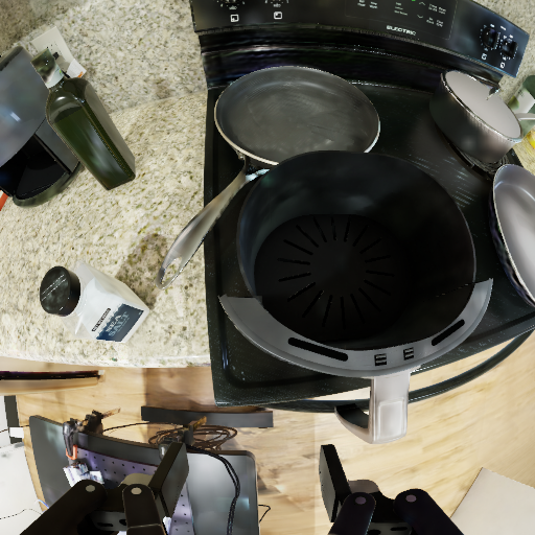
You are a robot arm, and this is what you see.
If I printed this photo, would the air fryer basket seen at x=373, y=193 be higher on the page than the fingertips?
yes
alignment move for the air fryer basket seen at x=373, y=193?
right 0.131 m and up 0.186 m
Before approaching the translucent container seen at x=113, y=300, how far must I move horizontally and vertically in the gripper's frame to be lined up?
left 0.176 m and up 0.062 m
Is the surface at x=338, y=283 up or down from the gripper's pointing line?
up
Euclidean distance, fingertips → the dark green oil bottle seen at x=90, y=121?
0.448 m
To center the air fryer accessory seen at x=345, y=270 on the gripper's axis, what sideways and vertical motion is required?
right 0.102 m and up 0.098 m
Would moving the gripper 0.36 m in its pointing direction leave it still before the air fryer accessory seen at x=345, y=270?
no
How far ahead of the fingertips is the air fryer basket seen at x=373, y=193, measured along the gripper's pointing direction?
0.163 m
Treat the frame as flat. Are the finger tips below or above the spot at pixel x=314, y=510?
above
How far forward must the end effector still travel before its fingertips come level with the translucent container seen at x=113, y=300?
0.162 m
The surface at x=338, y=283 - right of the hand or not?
yes
